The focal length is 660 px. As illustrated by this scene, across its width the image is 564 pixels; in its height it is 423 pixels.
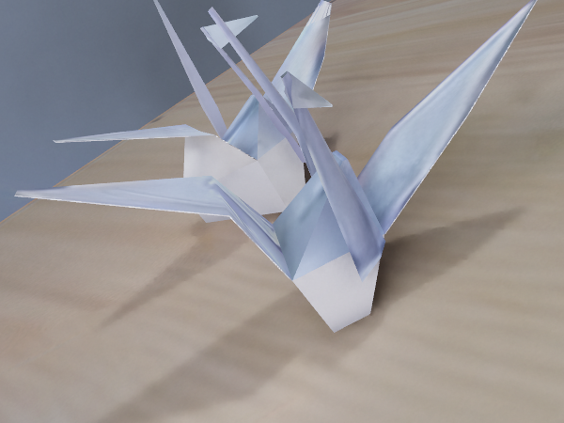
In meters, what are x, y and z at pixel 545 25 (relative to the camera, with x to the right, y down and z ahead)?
(0.149, -0.104, 0.376)

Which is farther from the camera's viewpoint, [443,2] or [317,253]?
[443,2]

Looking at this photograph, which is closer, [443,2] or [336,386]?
[336,386]

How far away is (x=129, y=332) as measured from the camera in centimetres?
26.2

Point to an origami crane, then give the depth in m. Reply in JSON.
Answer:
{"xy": [255, 168], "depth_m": 0.289}

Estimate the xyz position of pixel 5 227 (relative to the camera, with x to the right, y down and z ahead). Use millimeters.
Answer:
(-192, 12, 468)

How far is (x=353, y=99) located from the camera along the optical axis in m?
0.401

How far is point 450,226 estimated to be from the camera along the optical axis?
0.766 feet

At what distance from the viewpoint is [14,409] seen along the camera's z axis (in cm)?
24.6

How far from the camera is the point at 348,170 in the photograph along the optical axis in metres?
0.191

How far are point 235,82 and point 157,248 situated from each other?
0.275 m

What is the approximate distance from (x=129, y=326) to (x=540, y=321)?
0.531 feet

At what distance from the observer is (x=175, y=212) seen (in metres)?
0.357

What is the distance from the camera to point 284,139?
0.295 metres

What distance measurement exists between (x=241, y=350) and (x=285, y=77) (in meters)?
0.095

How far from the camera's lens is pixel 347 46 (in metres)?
0.519

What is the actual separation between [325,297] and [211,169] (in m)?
0.115
